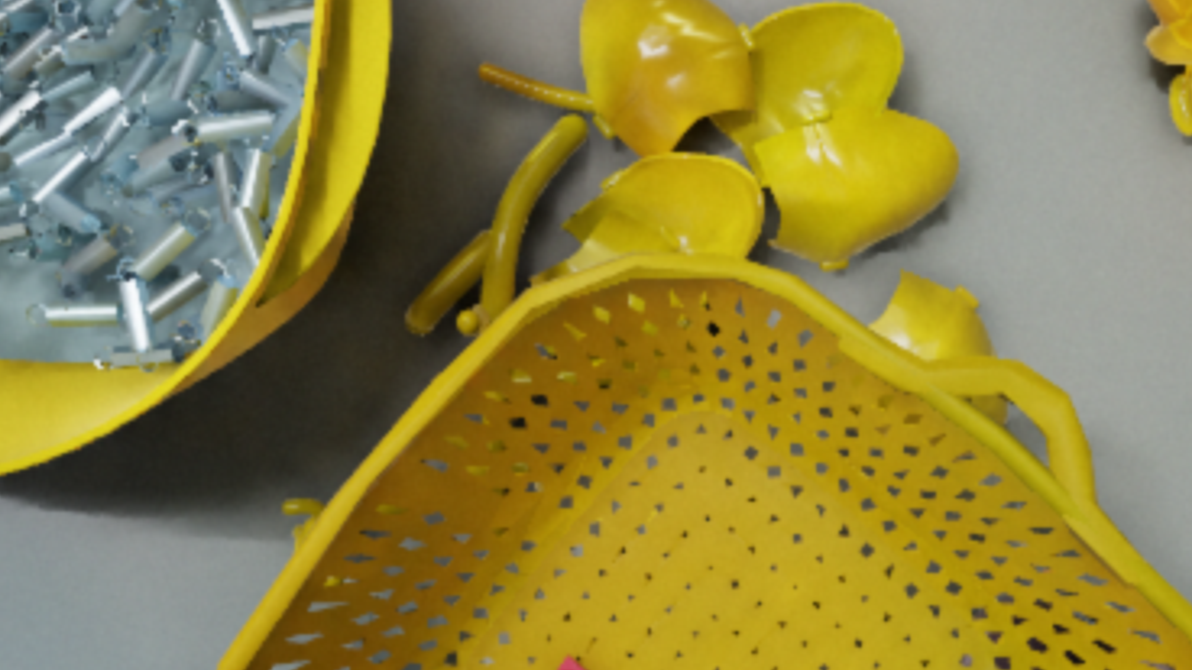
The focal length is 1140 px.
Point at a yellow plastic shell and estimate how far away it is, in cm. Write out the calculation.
Location: (814, 166)
Edge pixels: (780, 217), (939, 127)
Apparent span = sqrt((939 - 780)**2 + (217 - 127)**2) = 183 px
True span ~ 4.1 cm
Distance = focal length * true span / apparent span = 1140 * 4.1 / 183 = 25.5 cm
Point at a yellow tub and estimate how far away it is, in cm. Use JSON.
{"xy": [27, 402], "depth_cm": 21.8}
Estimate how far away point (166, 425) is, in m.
0.283
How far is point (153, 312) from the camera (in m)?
0.230
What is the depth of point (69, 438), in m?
0.179
